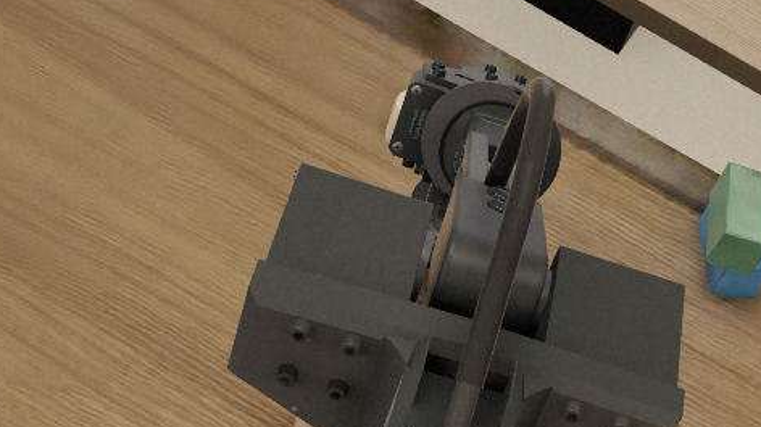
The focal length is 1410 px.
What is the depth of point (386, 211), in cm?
34.3
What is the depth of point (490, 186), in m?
0.397
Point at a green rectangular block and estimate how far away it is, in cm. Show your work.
Pixel: (736, 215)
Opposite edges: (736, 272), (743, 166)
Size in the image = sqrt((743 - 736)**2 + (272 - 166)**2) = 106 px
Actual size ~ 6.8 cm
Depth = focal length * actual size / size in the image = 1410 * 6.8 / 106 = 90.5 cm
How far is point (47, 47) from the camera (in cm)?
82.8
